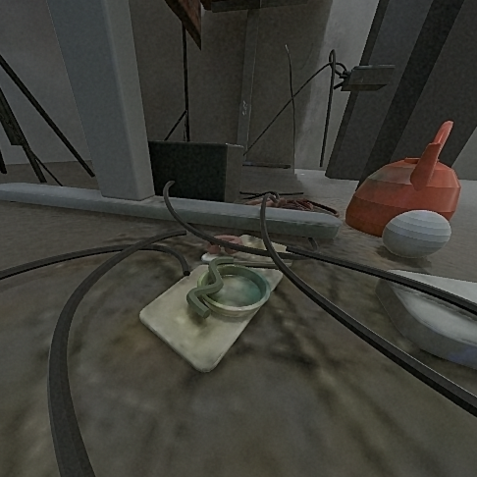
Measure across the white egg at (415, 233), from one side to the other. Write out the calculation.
Physical size ~ 5.6 cm
Opposite edges: (411, 211), (421, 257)
Size in the image = sqrt((421 - 411)**2 + (257 - 211)**2) = 47 px
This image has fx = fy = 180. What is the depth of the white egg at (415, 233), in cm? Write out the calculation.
Distance = focal length * physical size / size in the image = 180 * 5.6 / 47 = 21.4 cm
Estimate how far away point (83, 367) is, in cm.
10.9
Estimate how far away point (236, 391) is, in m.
0.102
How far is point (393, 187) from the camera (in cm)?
27.5
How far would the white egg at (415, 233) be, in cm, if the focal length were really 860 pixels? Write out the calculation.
Distance = focal length * physical size / size in the image = 860 * 5.6 / 47 = 102.5 cm
